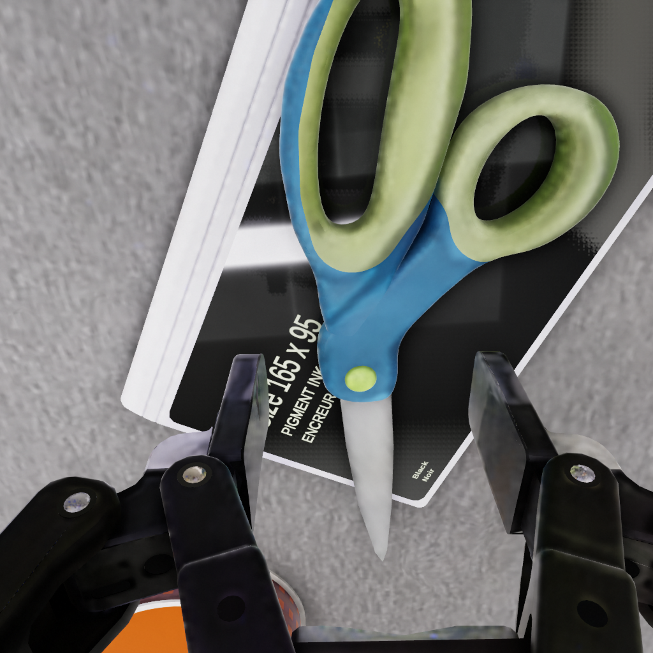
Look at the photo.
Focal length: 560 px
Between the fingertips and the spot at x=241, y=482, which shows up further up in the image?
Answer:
the fingertips
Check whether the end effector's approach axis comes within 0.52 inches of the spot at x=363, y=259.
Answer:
nope
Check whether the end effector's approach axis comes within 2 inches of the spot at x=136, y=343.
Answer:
nope
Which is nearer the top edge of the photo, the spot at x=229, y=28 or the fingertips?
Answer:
the spot at x=229, y=28
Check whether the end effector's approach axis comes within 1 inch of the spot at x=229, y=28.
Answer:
nope
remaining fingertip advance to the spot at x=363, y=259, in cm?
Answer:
2.1 centimetres
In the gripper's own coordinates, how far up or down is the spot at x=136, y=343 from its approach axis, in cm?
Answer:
2.1 centimetres down
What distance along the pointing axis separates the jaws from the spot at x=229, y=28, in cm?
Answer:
5.5 centimetres
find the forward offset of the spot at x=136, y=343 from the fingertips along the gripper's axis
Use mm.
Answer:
52 millimetres
